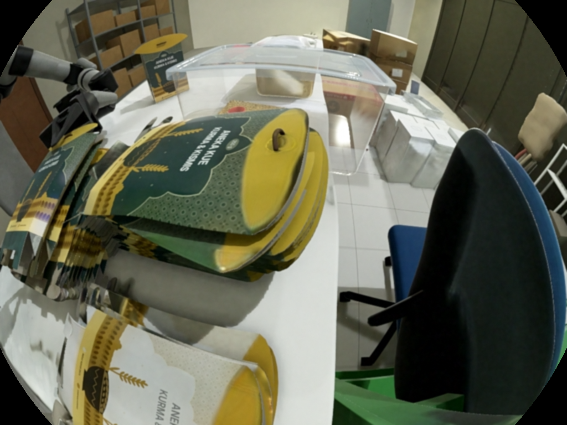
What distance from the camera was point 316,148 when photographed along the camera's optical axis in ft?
0.604

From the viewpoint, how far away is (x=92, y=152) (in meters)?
0.211

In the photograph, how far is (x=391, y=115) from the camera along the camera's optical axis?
51.15 inches

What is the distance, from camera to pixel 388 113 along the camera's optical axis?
1.344 metres

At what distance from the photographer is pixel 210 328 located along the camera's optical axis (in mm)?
168

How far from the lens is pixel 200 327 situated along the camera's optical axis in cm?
16.8

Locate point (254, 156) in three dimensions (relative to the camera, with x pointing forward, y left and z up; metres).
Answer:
(0.140, 0.019, 0.037)

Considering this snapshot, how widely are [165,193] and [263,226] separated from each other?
70 mm

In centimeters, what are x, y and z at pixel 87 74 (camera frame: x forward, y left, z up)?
(31.6, 51.7, 36.4)

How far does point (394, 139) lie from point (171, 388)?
156.6 cm

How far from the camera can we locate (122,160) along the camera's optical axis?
16.6cm

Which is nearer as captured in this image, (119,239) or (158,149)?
(158,149)

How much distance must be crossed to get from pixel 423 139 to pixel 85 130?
1.467 metres

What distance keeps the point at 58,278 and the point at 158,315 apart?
12.7 cm

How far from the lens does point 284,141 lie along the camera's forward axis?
0.491ft

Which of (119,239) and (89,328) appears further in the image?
(119,239)
